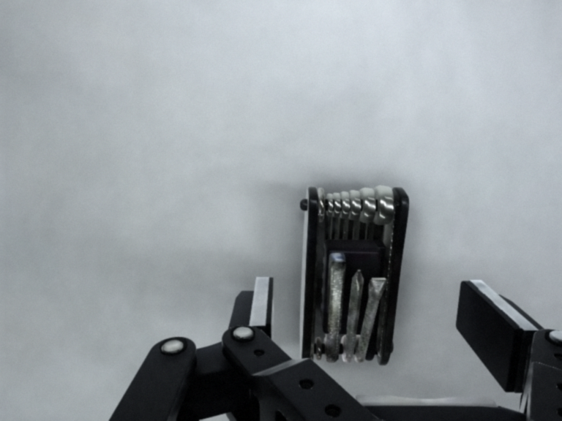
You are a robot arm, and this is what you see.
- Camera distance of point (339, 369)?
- Approx. 0.215 m
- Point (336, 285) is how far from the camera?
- Approx. 0.164 m
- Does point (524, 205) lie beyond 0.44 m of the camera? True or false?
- False
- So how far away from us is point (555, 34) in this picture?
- Approx. 0.170 m
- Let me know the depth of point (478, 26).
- Approx. 0.169 m
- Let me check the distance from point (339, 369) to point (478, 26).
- Approx. 0.179 m
